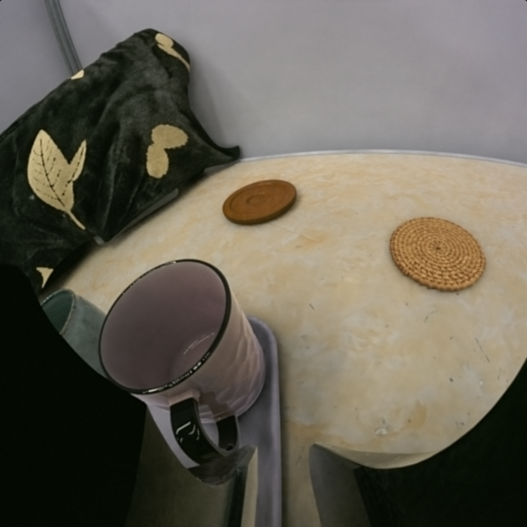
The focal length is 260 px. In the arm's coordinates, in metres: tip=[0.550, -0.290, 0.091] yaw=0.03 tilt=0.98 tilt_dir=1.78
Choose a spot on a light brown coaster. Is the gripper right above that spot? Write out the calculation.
Light brown coaster: pixel (460, 262)
Spot straight below the gripper: (301, 452)
Gap right in the image ≈ 0.172 m
Gap up in the image ≈ 0.132 m
Image right, in the arm's axes = (cos(yaw), sin(yaw)) = (cos(0.03), sin(0.03)) = (1.000, 0.030)
Image up, in the arm's axes = (-sin(yaw), cos(yaw)) = (-0.030, 1.000)
Move = gap right × image right + gap up × image up = 0.172 × (1.000, 0.030) + 0.132 × (-0.030, 1.000) = (0.168, 0.137) m
New position = tip + move = (0.550, -0.290) + (0.168, 0.137) = (0.718, -0.153) m
Length of the move = √(0.168² + 0.137²) = 0.217 m
Lined up (within 0.02 m)? 0.217 ≥ 0.02, so no
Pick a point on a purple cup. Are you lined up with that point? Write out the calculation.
Purple cup: pixel (207, 341)
Spot straight below the gripper: (301, 452)
Gap right in the image ≈ -0.073 m
Gap up in the image ≈ 0.091 m
Image right, in the arm's axes = (cos(yaw), sin(yaw)) = (cos(0.03), sin(0.03)) = (1.000, 0.030)
Image up, in the arm's axes = (-sin(yaw), cos(yaw)) = (-0.030, 1.000)
Move = gap right × image right + gap up × image up = -0.073 × (1.000, 0.030) + 0.091 × (-0.030, 1.000) = (-0.076, 0.089) m
New position = tip + move = (0.550, -0.290) + (-0.076, 0.089) = (0.474, -0.201) m
Length of the move = √((-0.076)² + 0.089²) = 0.117 m
Lined up (within 0.02 m)? 0.117 ≥ 0.02, so no
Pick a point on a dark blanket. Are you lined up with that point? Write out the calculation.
Dark blanket: pixel (55, 194)
Spot straight below the gripper: (301, 452)
Gap right in the image ≈ -0.328 m
Gap up in the image ≈ 0.277 m
Image right, in the arm's axes = (cos(yaw), sin(yaw)) = (cos(0.03), sin(0.03)) = (1.000, 0.030)
Image up, in the arm's axes = (-sin(yaw), cos(yaw)) = (-0.030, 1.000)
Move = gap right × image right + gap up × image up = -0.328 × (1.000, 0.030) + 0.277 × (-0.030, 1.000) = (-0.336, 0.267) m
New position = tip + move = (0.550, -0.290) + (-0.336, 0.267) = (0.214, -0.023) m
Length of the move = √((-0.336)² + 0.267²) = 0.429 m
Lined up (within 0.02 m)? 0.429 ≥ 0.02, so no
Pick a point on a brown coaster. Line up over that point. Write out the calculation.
Brown coaster: pixel (248, 204)
Spot straight below the gripper: (301, 452)
Gap right in the image ≈ -0.047 m
Gap up in the image ≈ 0.304 m
Image right, in the arm's axes = (cos(yaw), sin(yaw)) = (cos(0.03), sin(0.03)) = (1.000, 0.030)
Image up, in the arm's axes = (-sin(yaw), cos(yaw)) = (-0.030, 1.000)
Move = gap right × image right + gap up × image up = -0.047 × (1.000, 0.030) + 0.304 × (-0.030, 1.000) = (-0.056, 0.303) m
New position = tip + move = (0.550, -0.290) + (-0.056, 0.303) = (0.494, 0.013) m
Length of the move = √((-0.056)² + 0.303²) = 0.308 m
Lined up before the move (within 0.02 m)? 0.308 ≥ 0.02, so no
